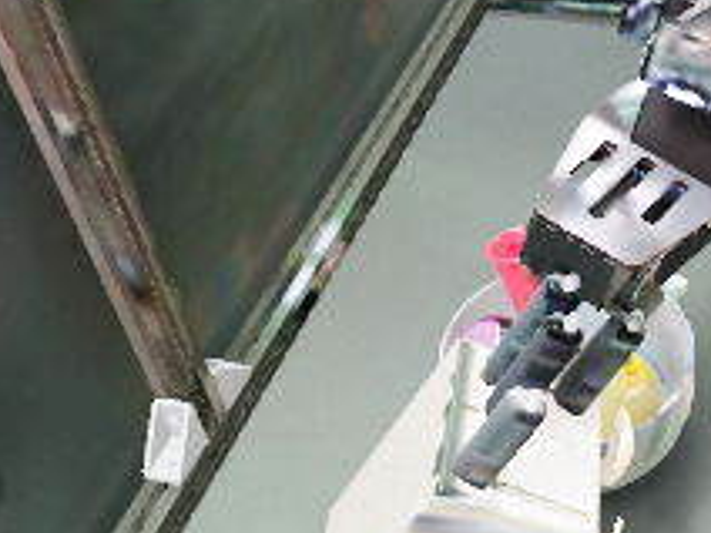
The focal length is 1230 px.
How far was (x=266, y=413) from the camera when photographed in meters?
0.641

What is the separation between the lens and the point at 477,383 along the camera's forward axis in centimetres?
45.0

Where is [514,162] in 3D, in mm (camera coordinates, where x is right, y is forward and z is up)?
(99, 754, 64)

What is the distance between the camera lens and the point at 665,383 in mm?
590

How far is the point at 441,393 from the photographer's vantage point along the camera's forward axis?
45.6 centimetres

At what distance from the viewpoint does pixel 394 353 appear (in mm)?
655

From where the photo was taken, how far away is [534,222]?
40.9cm

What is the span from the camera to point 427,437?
450mm

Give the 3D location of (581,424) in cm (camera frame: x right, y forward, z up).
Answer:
(8.6, 45.8, -6.0)

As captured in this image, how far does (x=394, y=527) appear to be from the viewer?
1.459 ft

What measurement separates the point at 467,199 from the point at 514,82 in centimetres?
12.2

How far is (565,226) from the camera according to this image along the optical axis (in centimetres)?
40.2

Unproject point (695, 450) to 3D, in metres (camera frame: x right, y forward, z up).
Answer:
(0.162, 0.569, -0.088)
